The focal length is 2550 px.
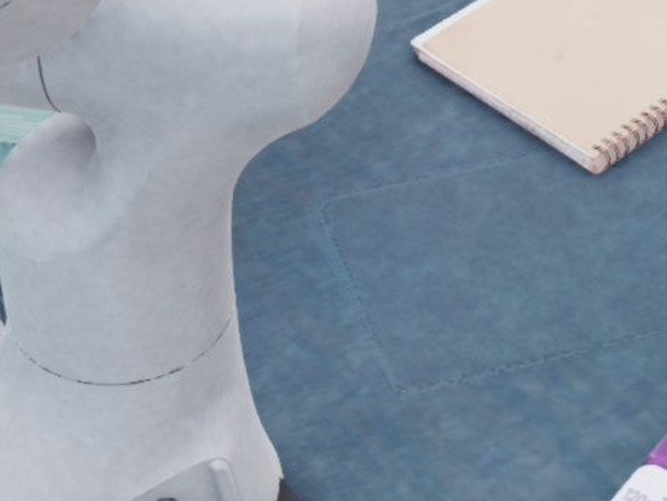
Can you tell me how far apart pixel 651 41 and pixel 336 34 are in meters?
0.569

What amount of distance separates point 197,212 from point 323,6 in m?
0.134

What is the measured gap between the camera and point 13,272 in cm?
116.8

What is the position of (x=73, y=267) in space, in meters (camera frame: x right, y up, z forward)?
(-0.116, -0.007, 1.140)

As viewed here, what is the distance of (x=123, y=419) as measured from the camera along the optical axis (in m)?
1.204

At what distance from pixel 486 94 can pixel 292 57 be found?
1.732ft

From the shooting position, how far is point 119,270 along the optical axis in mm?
1139

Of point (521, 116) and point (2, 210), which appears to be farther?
point (521, 116)

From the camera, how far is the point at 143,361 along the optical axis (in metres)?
1.184

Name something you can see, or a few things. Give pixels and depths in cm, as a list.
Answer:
- notebook [611,67]: 156.2 cm

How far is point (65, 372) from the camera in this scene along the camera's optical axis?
1.193m

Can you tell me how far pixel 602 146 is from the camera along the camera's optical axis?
4.957 feet

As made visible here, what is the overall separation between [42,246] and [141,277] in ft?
0.151

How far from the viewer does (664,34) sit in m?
1.583

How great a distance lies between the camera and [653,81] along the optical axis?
155.1cm

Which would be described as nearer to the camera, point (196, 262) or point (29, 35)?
point (29, 35)

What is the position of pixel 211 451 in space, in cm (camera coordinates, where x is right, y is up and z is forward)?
(-5.9, -9.7, 123.0)

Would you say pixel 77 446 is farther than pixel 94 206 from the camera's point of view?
Yes
